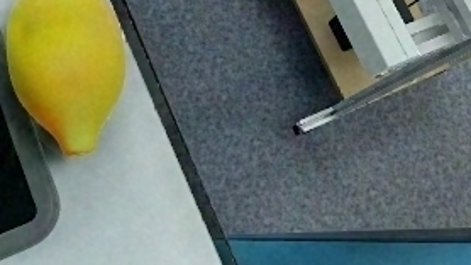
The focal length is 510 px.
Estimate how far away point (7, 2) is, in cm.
20.0
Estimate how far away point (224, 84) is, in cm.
89.8
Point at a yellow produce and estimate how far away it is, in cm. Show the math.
Pixel: (49, 82)
Edges: (6, 57), (124, 57)
Size in the image = 124 − 6 = 118 px
Physical size ≈ 3.8 cm
Distance from the camera = focal length × physical size ÷ size in the image = 510 × 3.8 ÷ 118 = 16.4 cm
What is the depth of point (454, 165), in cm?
95.7
